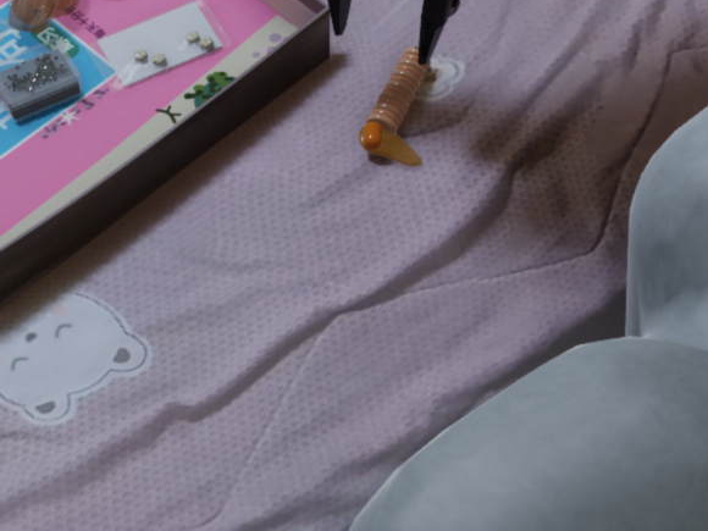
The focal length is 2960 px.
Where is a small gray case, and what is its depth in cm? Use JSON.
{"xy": [40, 67], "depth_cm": 171.2}
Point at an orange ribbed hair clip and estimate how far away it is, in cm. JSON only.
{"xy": [383, 138], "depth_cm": 167.6}
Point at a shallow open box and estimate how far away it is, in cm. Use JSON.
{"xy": [220, 109], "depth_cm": 167.9}
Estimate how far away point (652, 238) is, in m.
0.940
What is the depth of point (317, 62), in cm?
173.6
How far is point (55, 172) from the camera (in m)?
1.685
